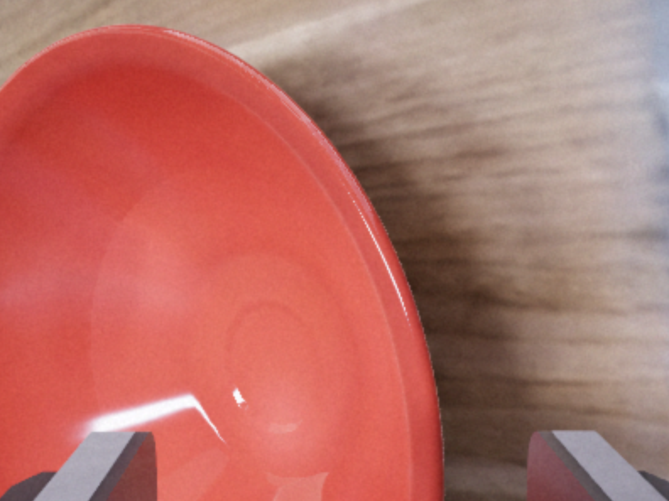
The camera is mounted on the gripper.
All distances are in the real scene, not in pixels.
What's the distance between pixel 41,474 and pixel 433,231? Measured point to point, pixel 41,474 and pixel 433,231 are 13.6 cm apart.
Let me know the depth of pixel 303,463. The range from the camera to pixel 303,463 is 25.9 cm.
Looking at this photo, what's the depth of pixel 210,311? Pixel 210,311 sits 27.4 cm from the camera.
What margin of depth does pixel 54,285 have over pixel 433,231? Relative to pixel 433,231, pixel 54,285 is further back by 4.2 cm.
Seen from the camera, which is farther off, pixel 404,16 or pixel 41,474? Looking at pixel 404,16 and pixel 41,474, the one further back is pixel 404,16.
